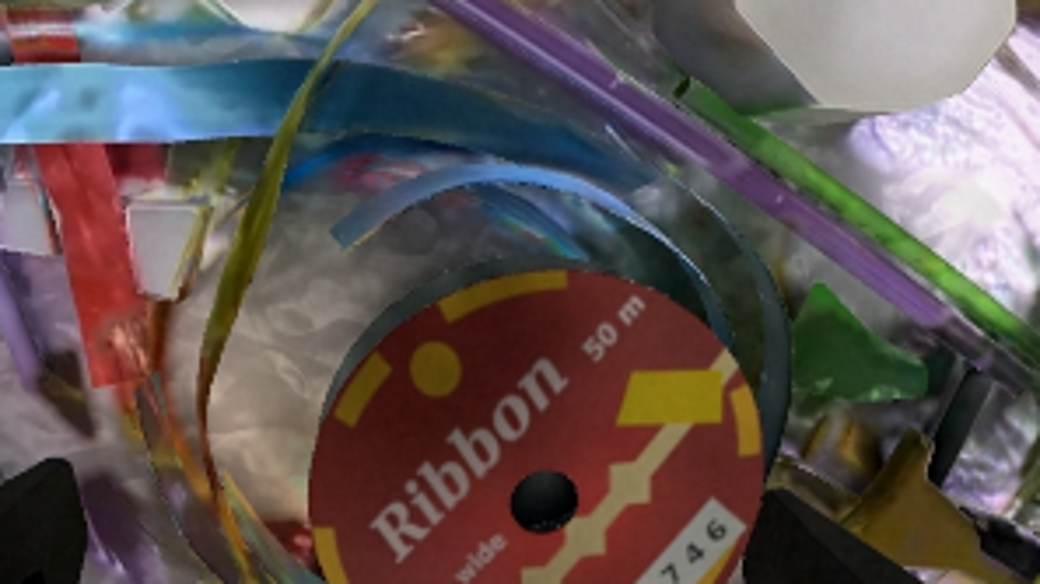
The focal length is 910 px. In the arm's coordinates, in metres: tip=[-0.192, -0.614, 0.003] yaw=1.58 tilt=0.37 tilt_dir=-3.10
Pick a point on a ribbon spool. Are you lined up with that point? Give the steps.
Ribbon spool: at (491, 463)
Where the gripper would land: (422, 437)
Offset right in the image ≈ 0.012 m
Offset up in the image ≈ -0.005 m
Image right, in the arm's axes = (cos(yaw), sin(yaw)) = (cos(1.58), sin(1.58)) = (-0.009, 1.000)
Image up, in the arm's axes = (-sin(yaw), cos(yaw)) = (-1.000, -0.009)
Move = offset right · image right + offset up · image up = 0.012 · (-0.009, 1.000) + (-0.005) · (-1.000, -0.009) = (0.005, 0.012) m
Goal = tip + move = (-0.192, -0.614) + (0.005, 0.012) = (-0.187, -0.602) m
Distance to move = √(0.005² + 0.012²) = 0.013 m
Lined up (within 0.02 m)? 0.013 < 0.02, so yes
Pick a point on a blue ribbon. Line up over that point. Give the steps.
Blue ribbon: at (481, 117)
Where the gripper would land: (422, 437)
Offset right in the image ≈ 0.007 m
Offset up in the image ≈ 0.052 m
Image right, in the arm's axes = (cos(yaw), sin(yaw)) = (cos(1.58), sin(1.58)) = (-0.009, 1.000)
Image up, in the arm's axes = (-sin(yaw), cos(yaw)) = (-1.000, -0.009)
Move = offset right · image right + offset up · image up = 0.007 · (-0.009, 1.000) + 0.052 · (-1.000, -0.009) = (-0.052, 0.007) m
Goal = tip + move = (-0.192, -0.614) + (-0.052, 0.007) = (-0.244, -0.607) m
Distance to move = √((-0.052)² + 0.007²) = 0.052 m
Lined up before moving (within 0.02 m)? 0.052 ≥ 0.02, so no
